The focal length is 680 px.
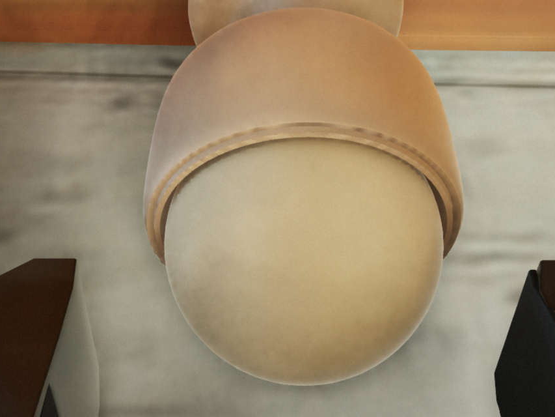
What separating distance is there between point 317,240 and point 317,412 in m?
0.05

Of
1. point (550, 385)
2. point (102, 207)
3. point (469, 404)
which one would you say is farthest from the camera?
point (102, 207)

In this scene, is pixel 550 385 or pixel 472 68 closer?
pixel 550 385

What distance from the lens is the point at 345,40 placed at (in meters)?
0.09

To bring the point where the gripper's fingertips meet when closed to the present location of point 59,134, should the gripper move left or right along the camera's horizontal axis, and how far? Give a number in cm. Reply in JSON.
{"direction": "left", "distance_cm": 5.4}

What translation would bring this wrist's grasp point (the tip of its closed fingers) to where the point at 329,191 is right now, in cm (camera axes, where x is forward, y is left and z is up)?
(-0.9, -0.4, 1.9)

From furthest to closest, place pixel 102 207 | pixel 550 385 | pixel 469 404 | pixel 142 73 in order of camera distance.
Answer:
pixel 142 73, pixel 102 207, pixel 469 404, pixel 550 385

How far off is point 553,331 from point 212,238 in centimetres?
4.1

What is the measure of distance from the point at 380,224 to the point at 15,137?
0.11 meters

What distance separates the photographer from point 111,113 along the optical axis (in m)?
0.16

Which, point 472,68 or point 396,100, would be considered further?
point 472,68

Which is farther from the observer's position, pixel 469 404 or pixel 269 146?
pixel 469 404

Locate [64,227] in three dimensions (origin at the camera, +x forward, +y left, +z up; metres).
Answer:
(0.142, 0.045, -0.004)

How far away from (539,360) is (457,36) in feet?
0.40

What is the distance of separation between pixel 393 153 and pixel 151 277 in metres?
0.07

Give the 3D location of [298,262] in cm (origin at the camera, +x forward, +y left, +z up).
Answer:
(8.1, -0.2, -0.7)

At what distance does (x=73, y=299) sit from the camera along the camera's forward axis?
3.11 inches

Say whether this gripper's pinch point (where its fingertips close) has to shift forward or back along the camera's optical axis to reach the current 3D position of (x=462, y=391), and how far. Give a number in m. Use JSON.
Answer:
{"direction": "forward", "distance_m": 0.030}

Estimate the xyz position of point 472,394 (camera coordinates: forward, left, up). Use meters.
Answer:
(0.121, -0.035, -0.033)

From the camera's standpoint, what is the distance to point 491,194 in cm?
15.1

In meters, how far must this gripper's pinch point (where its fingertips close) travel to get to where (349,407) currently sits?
0.03

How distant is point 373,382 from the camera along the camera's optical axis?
0.12m

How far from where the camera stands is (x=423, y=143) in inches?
3.50

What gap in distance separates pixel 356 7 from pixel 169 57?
0.07 m

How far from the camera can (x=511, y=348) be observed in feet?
0.29

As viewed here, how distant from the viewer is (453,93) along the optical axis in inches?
6.79

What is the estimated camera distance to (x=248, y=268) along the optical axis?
8.2 cm
